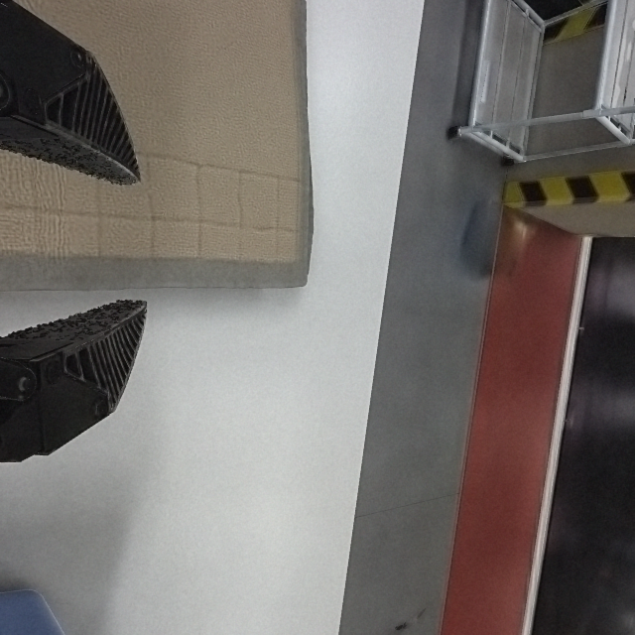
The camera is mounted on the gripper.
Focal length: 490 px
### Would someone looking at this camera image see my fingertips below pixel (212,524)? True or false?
false

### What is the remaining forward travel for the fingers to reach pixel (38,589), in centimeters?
5.6 centimeters

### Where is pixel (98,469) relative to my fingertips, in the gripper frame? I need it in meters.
0.072 meters left, 0.139 meters down, 0.083 meters forward

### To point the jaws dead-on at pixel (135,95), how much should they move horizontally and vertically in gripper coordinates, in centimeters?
3.5 centimeters left, 8.0 centimeters up

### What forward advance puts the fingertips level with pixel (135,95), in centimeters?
8.3 centimeters

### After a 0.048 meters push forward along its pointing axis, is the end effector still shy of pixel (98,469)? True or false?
true

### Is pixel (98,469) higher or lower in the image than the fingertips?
lower

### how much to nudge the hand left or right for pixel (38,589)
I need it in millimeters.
99 millimeters left

